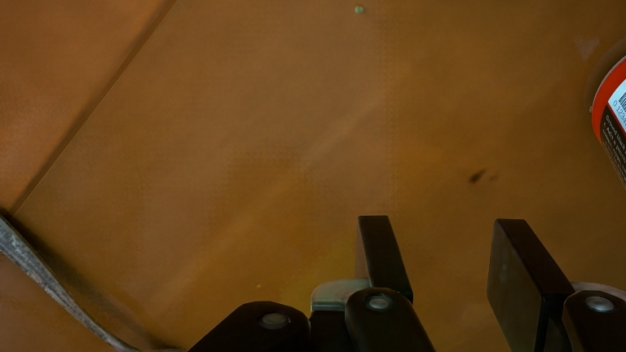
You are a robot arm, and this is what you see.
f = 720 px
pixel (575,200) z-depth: 0.29 metres.
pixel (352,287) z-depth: 0.14 metres.
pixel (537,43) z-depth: 0.24 metres.
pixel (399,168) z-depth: 0.27 metres.
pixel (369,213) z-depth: 0.29 metres.
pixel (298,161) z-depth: 0.27 metres.
